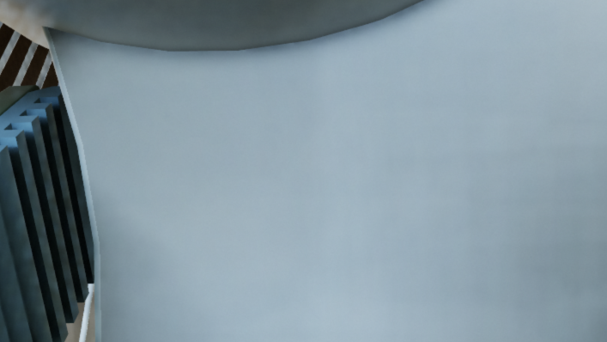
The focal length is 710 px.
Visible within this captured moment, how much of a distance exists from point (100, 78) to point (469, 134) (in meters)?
0.035

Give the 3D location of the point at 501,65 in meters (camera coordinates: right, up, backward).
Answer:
(0.017, 0.009, -0.062)

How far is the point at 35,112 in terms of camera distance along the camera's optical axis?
0.073 meters

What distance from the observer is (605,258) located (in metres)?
0.062

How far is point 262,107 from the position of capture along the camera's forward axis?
0.066 meters

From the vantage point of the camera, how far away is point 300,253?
0.066 m

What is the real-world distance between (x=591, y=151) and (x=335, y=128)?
0.022 m

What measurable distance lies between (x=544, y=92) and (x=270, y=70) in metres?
0.024

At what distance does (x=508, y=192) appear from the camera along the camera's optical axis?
63mm

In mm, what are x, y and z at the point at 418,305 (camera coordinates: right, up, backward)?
(11, -12, -65)

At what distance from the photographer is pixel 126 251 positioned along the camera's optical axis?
69mm

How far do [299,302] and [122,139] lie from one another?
23mm

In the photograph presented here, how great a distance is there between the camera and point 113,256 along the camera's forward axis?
6.9 centimetres

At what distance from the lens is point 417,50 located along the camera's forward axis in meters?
0.063

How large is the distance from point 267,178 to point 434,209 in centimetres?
1.6

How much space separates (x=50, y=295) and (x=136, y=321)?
0.035 feet

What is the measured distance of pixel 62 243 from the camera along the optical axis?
7.7 centimetres

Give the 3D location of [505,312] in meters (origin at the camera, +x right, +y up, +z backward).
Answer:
(0.018, -0.013, -0.064)
